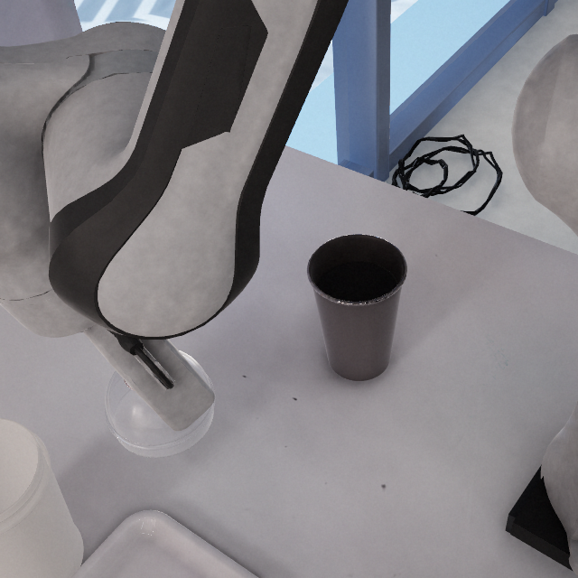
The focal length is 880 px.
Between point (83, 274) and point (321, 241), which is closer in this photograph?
point (83, 274)

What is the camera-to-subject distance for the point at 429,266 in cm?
95.1

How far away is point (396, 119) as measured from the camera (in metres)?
2.312

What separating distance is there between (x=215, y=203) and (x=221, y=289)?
0.162ft

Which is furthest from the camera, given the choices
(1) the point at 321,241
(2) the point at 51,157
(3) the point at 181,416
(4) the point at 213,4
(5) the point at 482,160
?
(5) the point at 482,160

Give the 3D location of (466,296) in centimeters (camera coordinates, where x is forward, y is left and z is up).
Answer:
(91.7, -18.5, -0.8)

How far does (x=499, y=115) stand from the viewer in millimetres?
2394

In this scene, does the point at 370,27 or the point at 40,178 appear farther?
the point at 370,27

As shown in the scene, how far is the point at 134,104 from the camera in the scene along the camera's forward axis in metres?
0.426

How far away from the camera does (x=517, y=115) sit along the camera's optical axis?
484 mm

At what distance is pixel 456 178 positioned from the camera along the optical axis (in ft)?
7.287

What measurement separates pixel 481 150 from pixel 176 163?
1.976 meters

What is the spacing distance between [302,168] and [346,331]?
355mm

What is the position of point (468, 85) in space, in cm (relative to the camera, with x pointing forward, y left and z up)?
(245.9, -50.0, 56.8)

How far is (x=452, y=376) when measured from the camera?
84.6cm

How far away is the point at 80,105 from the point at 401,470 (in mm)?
471

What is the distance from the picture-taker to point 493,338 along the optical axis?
875 millimetres

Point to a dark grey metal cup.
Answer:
(341, 284)
